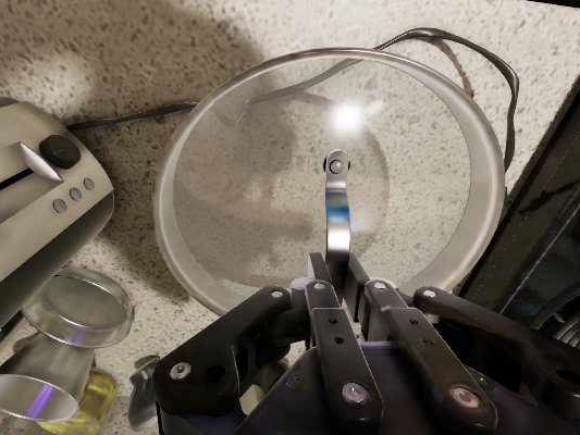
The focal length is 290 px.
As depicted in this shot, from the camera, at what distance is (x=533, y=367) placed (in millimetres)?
87

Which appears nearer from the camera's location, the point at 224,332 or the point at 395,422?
the point at 395,422

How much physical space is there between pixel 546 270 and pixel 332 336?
0.35 m

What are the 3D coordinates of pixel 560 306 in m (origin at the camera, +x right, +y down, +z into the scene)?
(0.303, 0.100, 0.344)

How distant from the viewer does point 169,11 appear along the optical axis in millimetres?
228

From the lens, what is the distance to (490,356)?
0.11 metres

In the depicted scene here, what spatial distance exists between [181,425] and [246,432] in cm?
2.2

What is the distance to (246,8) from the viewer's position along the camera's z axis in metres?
0.23

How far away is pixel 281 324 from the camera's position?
0.12 meters

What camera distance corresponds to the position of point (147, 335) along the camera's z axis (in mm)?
422

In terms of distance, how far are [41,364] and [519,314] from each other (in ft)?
1.89

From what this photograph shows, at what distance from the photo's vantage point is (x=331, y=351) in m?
0.08

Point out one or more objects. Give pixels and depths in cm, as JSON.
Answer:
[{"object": "shallow dish", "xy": [81, 300], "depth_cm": 37.8}, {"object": "black power cord", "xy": [513, 78], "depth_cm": 22.9}, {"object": "small steel cup", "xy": [20, 385], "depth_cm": 38.1}]

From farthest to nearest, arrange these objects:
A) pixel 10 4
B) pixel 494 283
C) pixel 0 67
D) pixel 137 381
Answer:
1. pixel 137 381
2. pixel 494 283
3. pixel 0 67
4. pixel 10 4

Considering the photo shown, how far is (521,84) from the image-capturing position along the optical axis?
0.894 ft

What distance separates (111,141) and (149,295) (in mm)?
206

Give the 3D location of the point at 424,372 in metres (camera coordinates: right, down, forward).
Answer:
(0.034, 0.039, 0.076)

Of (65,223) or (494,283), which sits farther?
(494,283)
